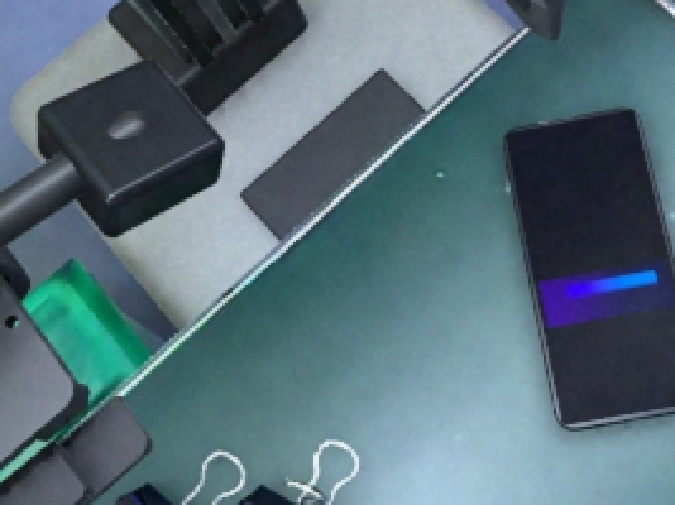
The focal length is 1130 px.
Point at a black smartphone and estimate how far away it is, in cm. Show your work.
Position in the image: (608, 180)
Edges: (573, 116), (634, 421)
Size in pixels = √((634 - 573)² + (421 - 116)²) = 311 px
Real size ≈ 14.7 cm
Depth = focal length · real size / size in pixels = 1130 · 14.7 / 311 = 53.4 cm
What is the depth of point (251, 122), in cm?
118.9
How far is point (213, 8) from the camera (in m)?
1.057
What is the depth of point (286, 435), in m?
0.529
